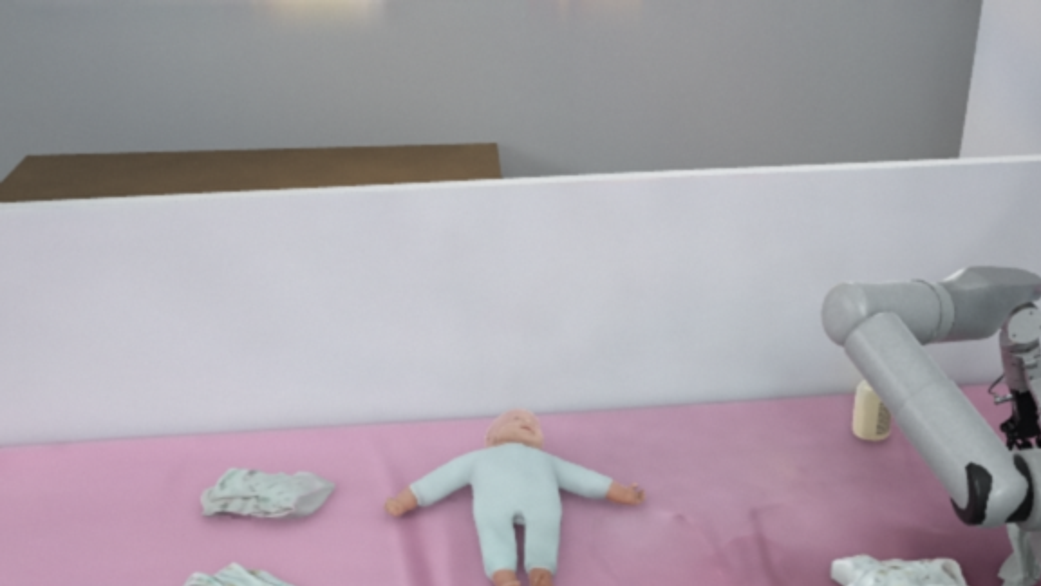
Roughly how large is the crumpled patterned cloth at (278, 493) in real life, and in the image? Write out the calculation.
Real size: about 22.4 cm
Opposite edges: (202, 492), (328, 495)
Size in pixels = sqrt((328 - 202)^2 + (495 - 492)^2) = 126 px
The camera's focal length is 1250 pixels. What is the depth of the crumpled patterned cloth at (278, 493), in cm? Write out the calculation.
Distance from the camera = focal length * real size / size in pixels = 1250 * 22.4 / 126 = 222.2 cm
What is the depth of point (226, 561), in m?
2.133
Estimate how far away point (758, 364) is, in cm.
260.3
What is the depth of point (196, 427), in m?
2.502
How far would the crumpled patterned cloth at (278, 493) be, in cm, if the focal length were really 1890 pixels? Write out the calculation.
Distance from the camera = focal length * real size / size in pixels = 1890 * 22.4 / 126 = 336.0 cm
